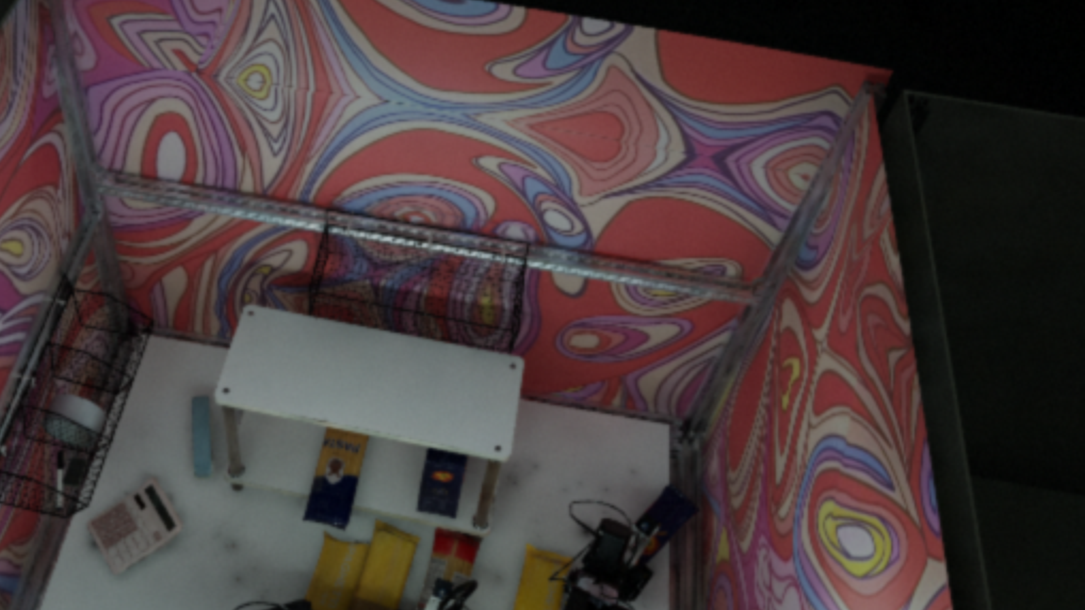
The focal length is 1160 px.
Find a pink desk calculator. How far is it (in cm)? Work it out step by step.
Location: (120, 536)
Opposite edges: (100, 550), (170, 503)
Span in the image = √((170 − 100)² + (550 − 503)²) = 84 px
Physical span ≈ 14.6 cm
Distance = focal length × physical span / span in the image = 1160 × 14.6 / 84 = 201.6 cm
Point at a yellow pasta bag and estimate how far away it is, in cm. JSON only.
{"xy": [344, 566], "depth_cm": 207.1}
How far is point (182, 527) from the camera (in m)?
2.090
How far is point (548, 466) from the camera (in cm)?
225.2
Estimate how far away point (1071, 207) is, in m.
1.748
